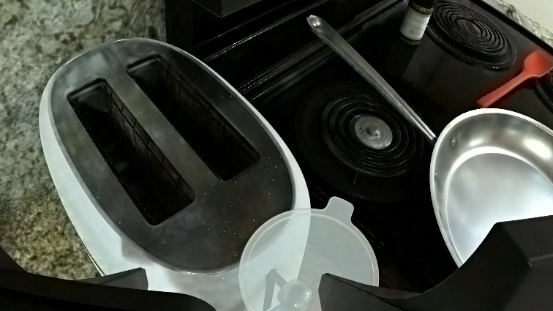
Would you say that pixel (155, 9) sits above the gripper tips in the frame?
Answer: Yes.
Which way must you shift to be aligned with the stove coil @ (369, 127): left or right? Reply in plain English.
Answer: Right, as far as I can tell.
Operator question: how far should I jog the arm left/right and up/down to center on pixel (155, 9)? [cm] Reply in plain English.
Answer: About 9.6 centimeters left and 5.3 centimeters up.
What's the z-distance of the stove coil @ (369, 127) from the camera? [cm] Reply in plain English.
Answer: Roughly 48.2 centimeters.
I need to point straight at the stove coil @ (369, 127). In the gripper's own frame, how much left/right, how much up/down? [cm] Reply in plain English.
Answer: Shift 16.5 centimeters right and 9.7 centimeters down.
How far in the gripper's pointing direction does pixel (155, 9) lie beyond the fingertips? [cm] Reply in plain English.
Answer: 32.2 centimeters.
